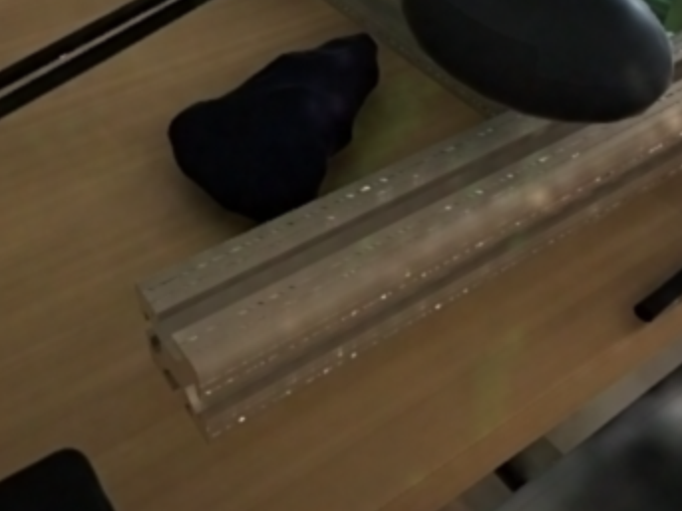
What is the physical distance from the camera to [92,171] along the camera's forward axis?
0.304 metres

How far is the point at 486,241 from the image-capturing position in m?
0.248

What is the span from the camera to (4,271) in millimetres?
267

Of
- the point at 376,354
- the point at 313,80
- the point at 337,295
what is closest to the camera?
the point at 337,295

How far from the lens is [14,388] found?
0.772 feet

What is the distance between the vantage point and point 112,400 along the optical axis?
0.767 ft

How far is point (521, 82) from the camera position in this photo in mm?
224

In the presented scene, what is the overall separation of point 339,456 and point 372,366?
33 millimetres

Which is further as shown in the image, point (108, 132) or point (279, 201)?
point (108, 132)

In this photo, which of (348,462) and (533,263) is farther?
(533,263)

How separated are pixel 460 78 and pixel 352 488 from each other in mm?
125

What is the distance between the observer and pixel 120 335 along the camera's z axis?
9.86 inches

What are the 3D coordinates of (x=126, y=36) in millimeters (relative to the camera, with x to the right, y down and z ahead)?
(-76, -77, 269)

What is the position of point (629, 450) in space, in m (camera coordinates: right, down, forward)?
(0.082, 0.055, 0.227)

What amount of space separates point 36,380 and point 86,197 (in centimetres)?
8.3

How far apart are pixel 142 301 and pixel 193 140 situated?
0.085m

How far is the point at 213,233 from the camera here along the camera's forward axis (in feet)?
0.929
